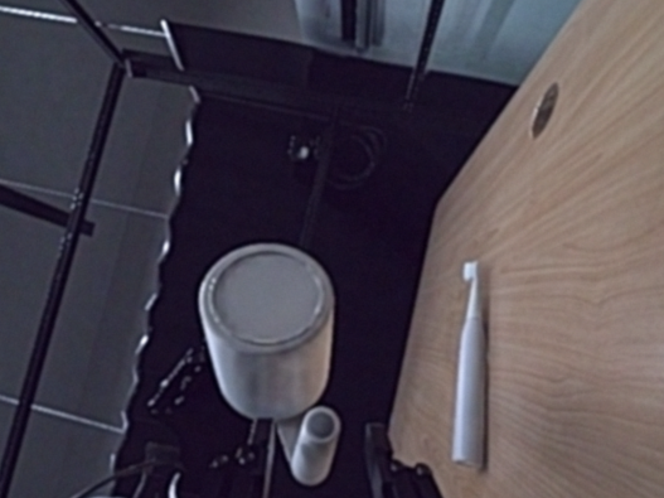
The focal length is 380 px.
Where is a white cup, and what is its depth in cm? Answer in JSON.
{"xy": [271, 366], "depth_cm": 17.7}
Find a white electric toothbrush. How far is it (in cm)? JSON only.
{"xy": [469, 370], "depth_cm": 36.4}
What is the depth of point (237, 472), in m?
0.140
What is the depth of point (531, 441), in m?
0.261
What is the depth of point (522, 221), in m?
0.363
